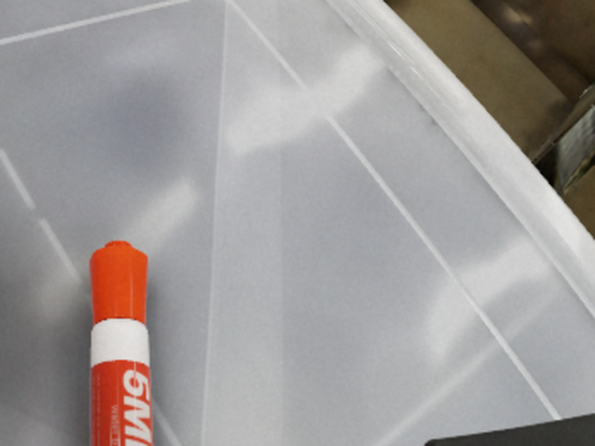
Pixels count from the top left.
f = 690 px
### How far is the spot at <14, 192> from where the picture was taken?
roughly 21.8 centimetres

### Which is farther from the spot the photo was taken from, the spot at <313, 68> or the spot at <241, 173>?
the spot at <313, 68>

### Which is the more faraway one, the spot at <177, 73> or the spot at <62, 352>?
the spot at <177, 73>

